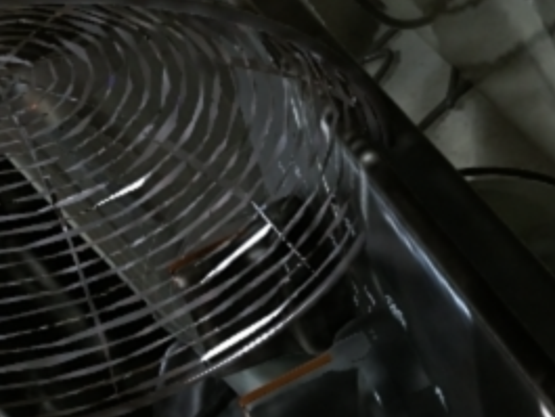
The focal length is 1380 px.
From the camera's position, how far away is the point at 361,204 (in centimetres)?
32.7

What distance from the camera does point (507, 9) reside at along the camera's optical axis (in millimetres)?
600

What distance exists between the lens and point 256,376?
1.994 feet

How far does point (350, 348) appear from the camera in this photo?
0.332m

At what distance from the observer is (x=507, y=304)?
25.5 cm

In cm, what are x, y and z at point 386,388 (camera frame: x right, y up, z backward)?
(2.6, -4.2, -32.4)

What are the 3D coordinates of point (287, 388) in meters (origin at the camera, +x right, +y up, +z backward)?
(0.003, -0.043, -0.330)

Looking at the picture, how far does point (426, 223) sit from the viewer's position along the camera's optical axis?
28.2 centimetres

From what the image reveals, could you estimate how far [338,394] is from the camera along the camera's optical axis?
1.092 ft

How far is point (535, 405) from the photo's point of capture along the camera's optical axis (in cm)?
24.5

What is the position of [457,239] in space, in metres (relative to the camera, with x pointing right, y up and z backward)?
(0.036, -0.006, -0.276)

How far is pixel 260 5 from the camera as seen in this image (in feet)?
1.274
